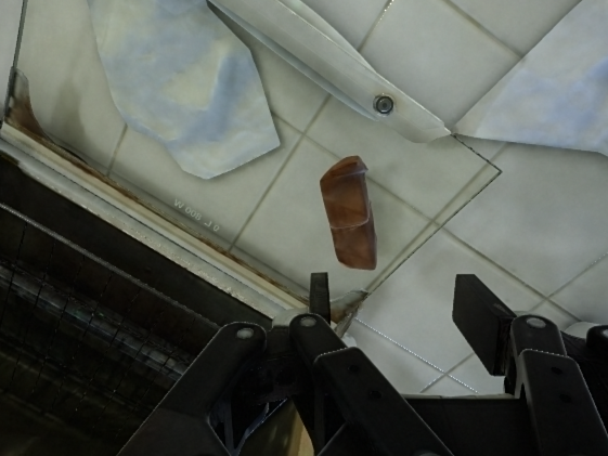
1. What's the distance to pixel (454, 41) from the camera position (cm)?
That's 22.1 cm.
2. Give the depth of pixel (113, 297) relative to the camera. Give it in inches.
It's 12.4 in away.
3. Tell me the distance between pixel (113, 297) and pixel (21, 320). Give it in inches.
It comes to 4.1 in.
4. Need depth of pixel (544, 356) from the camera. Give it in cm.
9.2 cm.
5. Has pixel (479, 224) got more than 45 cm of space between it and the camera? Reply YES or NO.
NO
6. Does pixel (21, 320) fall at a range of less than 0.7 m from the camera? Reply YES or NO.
YES
